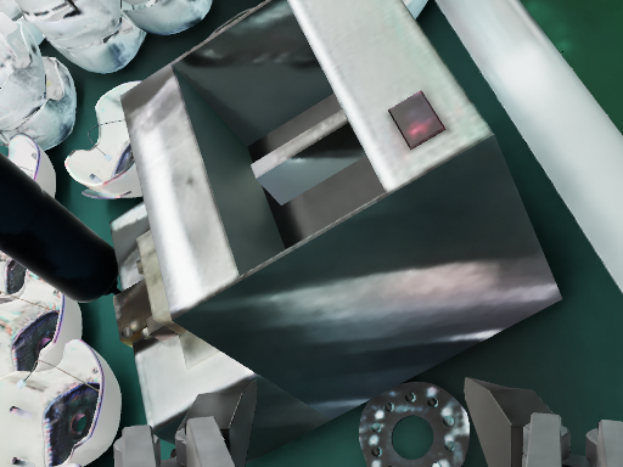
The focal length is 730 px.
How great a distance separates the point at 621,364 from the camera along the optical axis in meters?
0.333

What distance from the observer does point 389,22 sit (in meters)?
0.287

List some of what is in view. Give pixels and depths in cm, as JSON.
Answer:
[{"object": "grey metallic machine", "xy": [308, 150], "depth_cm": 31.0}]

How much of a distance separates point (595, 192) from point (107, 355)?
0.310 meters

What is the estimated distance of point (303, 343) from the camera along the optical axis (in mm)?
308

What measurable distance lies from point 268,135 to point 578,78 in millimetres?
178

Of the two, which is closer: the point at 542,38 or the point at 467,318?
the point at 467,318

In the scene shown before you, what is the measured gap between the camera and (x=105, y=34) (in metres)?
0.575

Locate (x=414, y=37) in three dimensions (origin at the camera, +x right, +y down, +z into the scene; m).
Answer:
(0.039, -0.075, 0.278)

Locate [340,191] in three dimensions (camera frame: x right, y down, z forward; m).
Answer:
(0.014, -0.020, 0.349)

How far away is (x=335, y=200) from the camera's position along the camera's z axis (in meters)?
0.348

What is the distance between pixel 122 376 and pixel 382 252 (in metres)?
0.248

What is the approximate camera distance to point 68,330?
45.7cm

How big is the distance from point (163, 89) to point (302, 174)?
75mm

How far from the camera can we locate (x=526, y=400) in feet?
0.608

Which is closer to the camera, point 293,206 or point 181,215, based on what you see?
point 181,215

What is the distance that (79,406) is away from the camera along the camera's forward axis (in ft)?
1.503

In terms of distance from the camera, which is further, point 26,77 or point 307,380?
point 26,77
